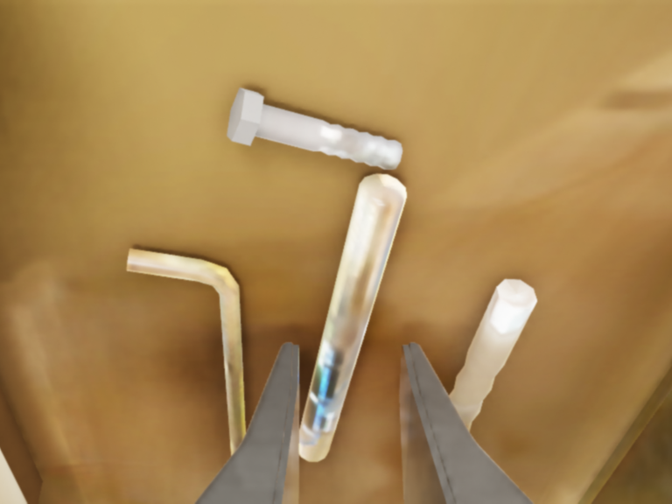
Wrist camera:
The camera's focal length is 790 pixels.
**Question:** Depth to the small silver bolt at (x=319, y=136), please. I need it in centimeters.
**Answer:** About 10.7 cm

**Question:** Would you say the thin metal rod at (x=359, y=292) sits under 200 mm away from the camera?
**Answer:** Yes

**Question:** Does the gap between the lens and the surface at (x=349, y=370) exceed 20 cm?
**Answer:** No

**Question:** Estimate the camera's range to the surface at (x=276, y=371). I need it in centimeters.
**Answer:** About 12.9 cm

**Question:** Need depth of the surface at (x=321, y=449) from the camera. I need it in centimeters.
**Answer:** About 16.4 cm

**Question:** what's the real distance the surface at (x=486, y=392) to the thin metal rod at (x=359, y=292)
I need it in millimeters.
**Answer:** About 40 mm

